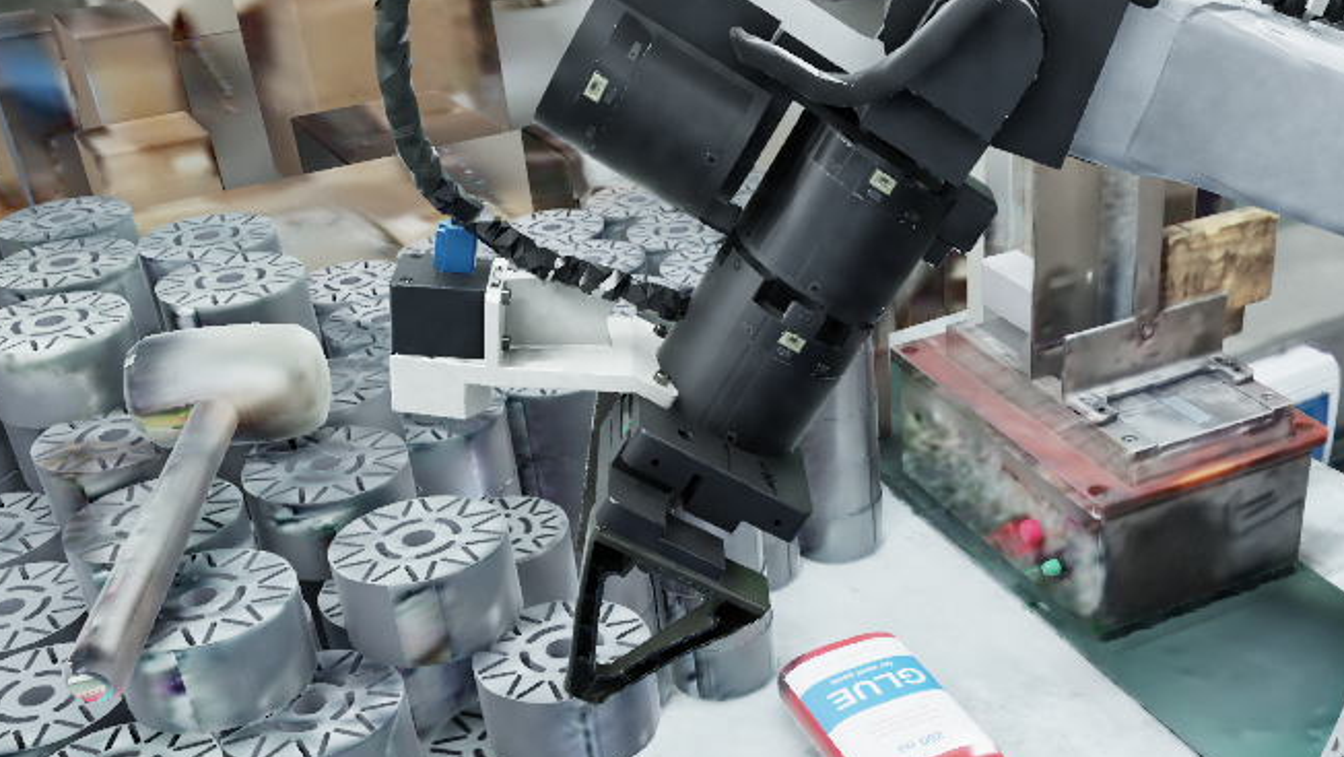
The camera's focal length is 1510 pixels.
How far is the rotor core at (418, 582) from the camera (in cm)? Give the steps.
True span: about 7.3 cm
Edge pixels: (338, 599), (515, 563)
Span in the image = sqrt((515 - 338)^2 + (599 - 563)^2) = 181 px
Distance = focal length * true span / span in the image = 1510 * 7.3 / 181 = 60.9 cm
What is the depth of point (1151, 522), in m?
1.012
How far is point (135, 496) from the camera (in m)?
0.680
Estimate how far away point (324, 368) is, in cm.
72.2
